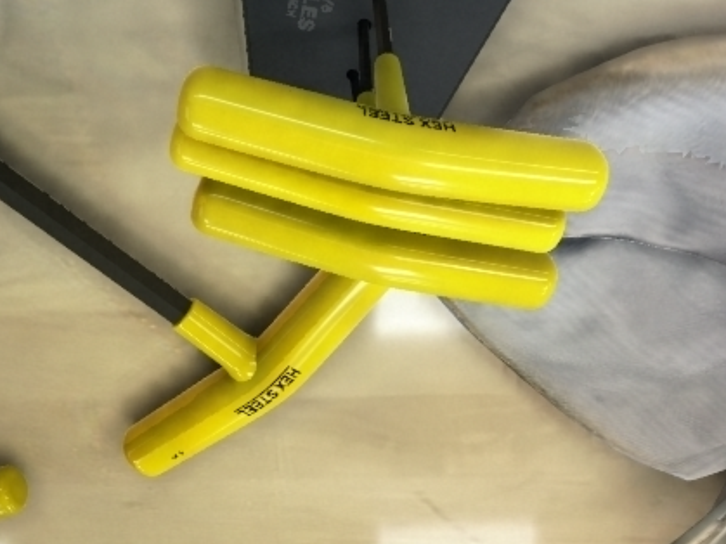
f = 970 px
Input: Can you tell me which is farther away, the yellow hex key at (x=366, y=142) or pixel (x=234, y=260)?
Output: Pixel (x=234, y=260).
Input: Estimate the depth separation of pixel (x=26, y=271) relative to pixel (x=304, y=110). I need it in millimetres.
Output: 165 mm.
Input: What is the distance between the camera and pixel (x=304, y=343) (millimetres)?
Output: 328 mm.
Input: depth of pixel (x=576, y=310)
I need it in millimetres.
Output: 306 mm.
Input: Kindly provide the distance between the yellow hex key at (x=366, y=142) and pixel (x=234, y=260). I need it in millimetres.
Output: 171 mm.
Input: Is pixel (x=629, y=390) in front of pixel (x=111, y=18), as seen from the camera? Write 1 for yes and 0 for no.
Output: 0
